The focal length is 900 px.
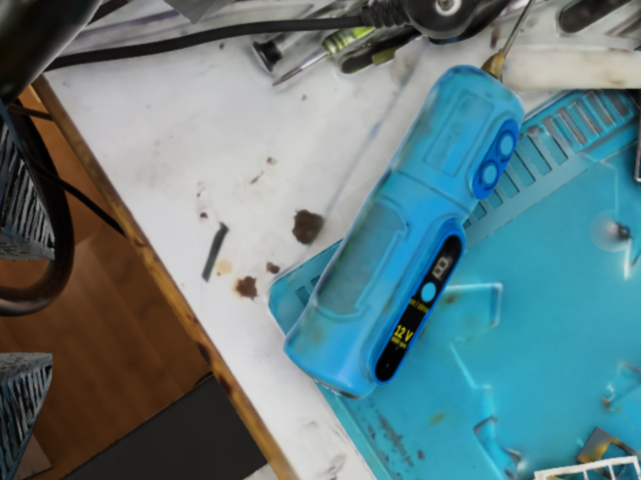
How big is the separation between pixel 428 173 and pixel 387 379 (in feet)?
0.240

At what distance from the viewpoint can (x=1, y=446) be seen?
16.1 cm

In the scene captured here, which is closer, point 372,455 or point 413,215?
point 413,215

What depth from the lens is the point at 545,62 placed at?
0.331 metres

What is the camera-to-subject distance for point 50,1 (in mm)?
260

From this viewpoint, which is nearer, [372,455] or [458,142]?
[458,142]

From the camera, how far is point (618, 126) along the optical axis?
0.335m

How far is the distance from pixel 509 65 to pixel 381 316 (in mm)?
107

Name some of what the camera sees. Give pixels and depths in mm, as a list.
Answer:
- grey sim tray [601, 444]: 326 mm

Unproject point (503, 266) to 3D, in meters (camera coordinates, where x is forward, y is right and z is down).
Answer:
(0.340, 0.070, 0.010)

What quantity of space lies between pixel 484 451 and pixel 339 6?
180mm

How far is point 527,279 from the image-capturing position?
0.338 m

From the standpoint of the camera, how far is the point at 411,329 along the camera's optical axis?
12.17 inches

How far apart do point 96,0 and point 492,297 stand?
0.574ft

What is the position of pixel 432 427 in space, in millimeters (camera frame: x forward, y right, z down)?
(340, 43, 72)

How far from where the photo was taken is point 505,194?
0.340 metres

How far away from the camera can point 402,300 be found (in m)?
0.310
